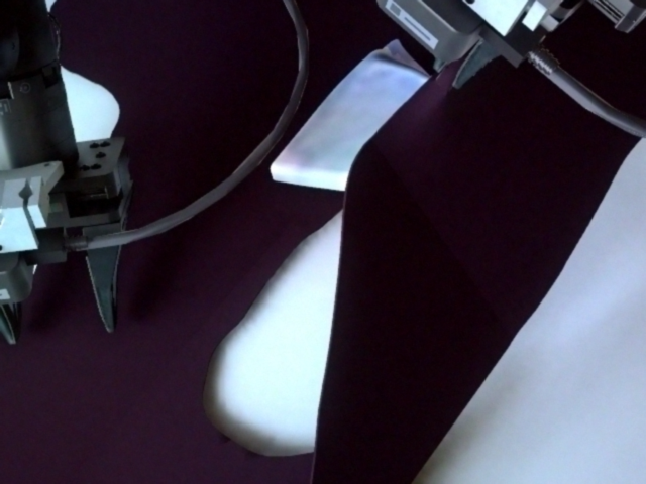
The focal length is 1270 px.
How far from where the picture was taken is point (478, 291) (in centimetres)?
66.1

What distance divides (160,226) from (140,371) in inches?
5.26

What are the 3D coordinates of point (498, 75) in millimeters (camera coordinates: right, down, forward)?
(86, -82, 620)

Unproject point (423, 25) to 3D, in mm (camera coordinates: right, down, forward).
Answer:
(38, -81, 475)

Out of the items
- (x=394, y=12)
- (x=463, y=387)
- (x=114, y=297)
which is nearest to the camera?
(x=394, y=12)

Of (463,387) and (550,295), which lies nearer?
(463,387)

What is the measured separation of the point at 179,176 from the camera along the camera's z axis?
0.783m

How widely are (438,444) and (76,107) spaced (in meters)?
0.328

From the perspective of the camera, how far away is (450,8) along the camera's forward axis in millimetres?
467

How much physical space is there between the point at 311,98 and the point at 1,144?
0.740ft

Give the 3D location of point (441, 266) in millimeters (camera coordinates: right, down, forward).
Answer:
(60, 12, 640)

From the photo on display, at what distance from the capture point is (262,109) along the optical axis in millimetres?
803

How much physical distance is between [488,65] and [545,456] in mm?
220

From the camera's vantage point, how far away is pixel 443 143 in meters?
0.616

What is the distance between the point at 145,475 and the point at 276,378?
9.0cm

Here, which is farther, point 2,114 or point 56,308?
point 56,308

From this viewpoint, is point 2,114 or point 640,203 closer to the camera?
point 2,114

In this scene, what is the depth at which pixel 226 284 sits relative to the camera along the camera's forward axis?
74.4cm

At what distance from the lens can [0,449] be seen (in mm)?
701

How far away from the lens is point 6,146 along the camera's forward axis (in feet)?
2.130

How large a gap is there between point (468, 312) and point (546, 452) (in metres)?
0.095

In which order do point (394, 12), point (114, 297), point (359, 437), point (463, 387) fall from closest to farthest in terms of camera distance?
point (394, 12) < point (359, 437) < point (463, 387) < point (114, 297)

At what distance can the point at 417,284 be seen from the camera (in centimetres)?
63.2
